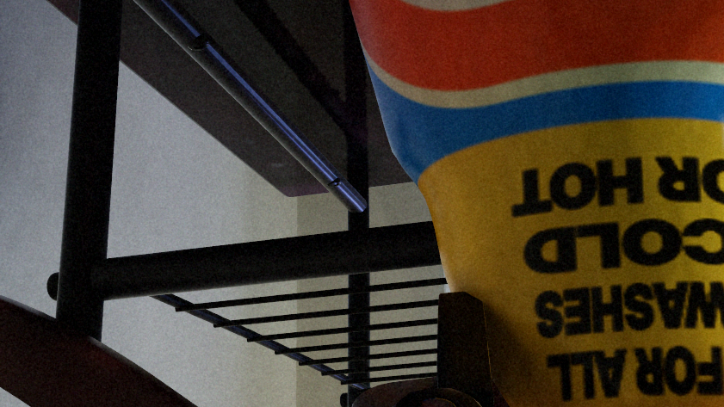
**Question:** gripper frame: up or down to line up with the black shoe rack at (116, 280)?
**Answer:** down

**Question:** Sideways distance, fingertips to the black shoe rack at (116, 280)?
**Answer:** left: 13.0 centimetres

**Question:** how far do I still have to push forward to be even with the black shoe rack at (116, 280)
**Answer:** 13.0 centimetres

